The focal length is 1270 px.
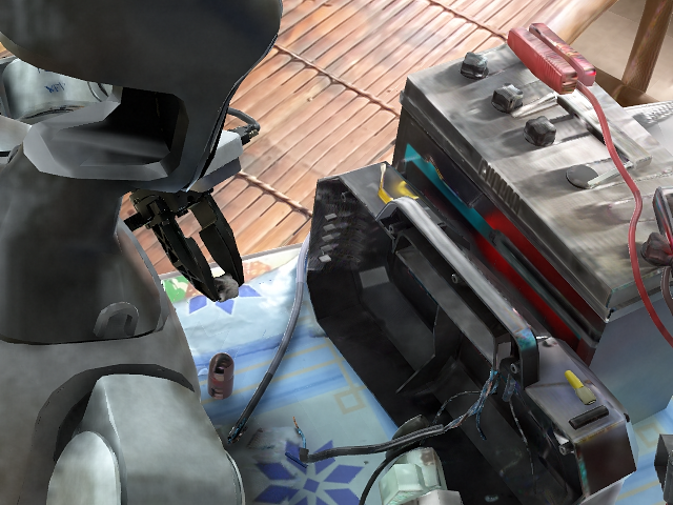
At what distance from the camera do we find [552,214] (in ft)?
2.902

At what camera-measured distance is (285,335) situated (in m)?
1.056

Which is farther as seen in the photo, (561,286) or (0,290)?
(561,286)

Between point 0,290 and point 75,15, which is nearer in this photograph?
point 75,15

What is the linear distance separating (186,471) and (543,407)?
310mm

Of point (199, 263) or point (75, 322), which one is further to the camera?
point (199, 263)

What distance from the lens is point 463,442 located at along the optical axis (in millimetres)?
1002

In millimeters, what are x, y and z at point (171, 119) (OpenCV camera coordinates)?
(-88, -71, 676)

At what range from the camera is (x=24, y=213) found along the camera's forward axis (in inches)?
24.61

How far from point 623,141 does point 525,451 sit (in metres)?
0.248

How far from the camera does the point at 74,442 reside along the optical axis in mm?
590

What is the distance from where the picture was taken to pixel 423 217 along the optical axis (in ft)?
2.899

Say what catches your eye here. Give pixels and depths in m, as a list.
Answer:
- black cable (434, 430): 0.904 m
- small ribbed cylinder (217, 387): 1.000 m
- grey cable (294, 316): 1.072 m
- red clamp (539, 42): 0.962 m

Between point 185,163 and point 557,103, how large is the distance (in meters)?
0.431

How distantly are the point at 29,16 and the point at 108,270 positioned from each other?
15.2 cm

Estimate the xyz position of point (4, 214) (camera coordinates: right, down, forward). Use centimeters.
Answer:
(-16.5, -1.9, 62.9)

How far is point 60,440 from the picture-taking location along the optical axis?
61.6 centimetres

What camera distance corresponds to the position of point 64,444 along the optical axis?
2.030 feet
